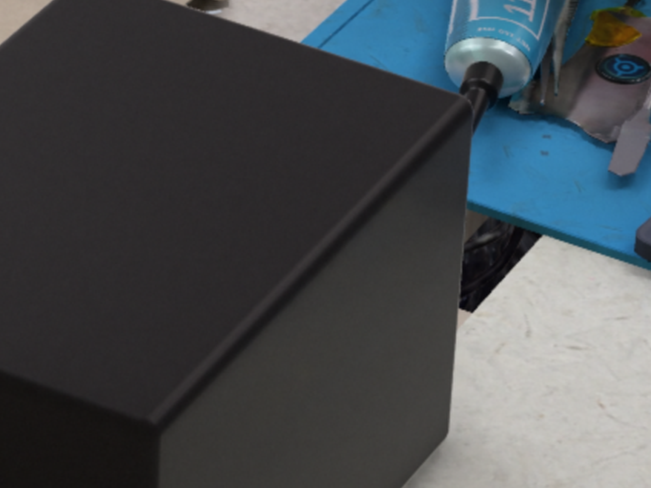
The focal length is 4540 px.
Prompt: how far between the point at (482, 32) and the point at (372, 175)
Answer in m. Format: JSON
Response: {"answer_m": 0.27}

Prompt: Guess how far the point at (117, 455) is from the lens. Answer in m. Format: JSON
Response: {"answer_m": 1.23}

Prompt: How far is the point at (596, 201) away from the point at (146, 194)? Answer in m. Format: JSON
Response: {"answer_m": 0.28}

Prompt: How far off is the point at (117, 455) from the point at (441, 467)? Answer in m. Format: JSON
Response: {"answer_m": 0.22}

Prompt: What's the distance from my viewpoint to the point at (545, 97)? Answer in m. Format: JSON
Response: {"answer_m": 1.60}

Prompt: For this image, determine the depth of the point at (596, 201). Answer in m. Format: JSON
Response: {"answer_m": 1.55}

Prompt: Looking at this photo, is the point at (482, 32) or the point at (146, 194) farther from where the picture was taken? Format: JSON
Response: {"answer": "point at (482, 32)"}

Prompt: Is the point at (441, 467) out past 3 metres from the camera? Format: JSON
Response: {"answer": false}

